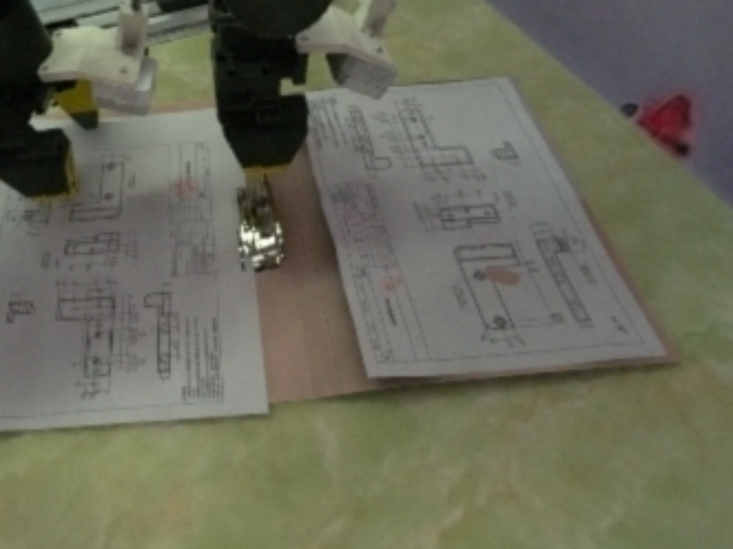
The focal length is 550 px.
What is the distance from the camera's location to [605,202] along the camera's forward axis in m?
0.517

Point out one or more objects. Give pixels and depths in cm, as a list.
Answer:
- pinkish-brown folder (297, 366): 37.6 cm
- white paper sheet (470, 175): 50.1 cm

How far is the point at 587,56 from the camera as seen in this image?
68.6 cm

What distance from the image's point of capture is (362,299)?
399 mm

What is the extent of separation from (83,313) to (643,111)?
590 mm

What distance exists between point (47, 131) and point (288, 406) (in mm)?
258

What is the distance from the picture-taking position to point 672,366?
43.7cm

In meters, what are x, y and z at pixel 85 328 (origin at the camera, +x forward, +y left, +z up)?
(0.356, 0.204, -0.039)

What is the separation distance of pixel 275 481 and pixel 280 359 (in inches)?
3.17

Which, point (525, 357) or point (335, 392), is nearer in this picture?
point (335, 392)

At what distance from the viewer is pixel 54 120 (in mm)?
459

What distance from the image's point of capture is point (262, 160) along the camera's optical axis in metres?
0.394

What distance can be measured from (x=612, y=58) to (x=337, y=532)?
570 millimetres

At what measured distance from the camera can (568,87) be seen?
60.0cm

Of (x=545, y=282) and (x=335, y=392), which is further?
(x=545, y=282)

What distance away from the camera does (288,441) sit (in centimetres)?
34.9

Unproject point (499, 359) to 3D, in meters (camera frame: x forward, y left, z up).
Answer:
(0.403, -0.078, -0.057)
